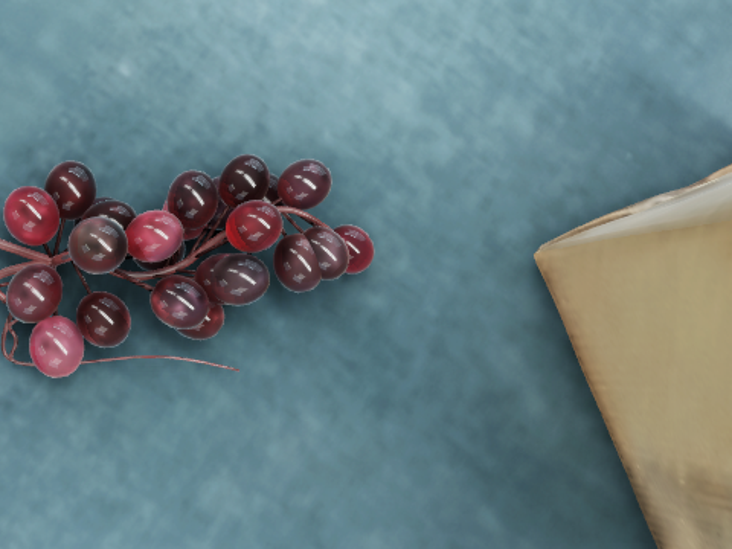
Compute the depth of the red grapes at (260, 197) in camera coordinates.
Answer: 15.0 inches
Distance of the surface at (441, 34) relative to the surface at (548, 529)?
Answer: 8.6 inches
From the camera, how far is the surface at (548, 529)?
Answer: 17.0 inches
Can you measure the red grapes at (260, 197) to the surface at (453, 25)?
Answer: 4.9 inches
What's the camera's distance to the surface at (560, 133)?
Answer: 17.6 inches
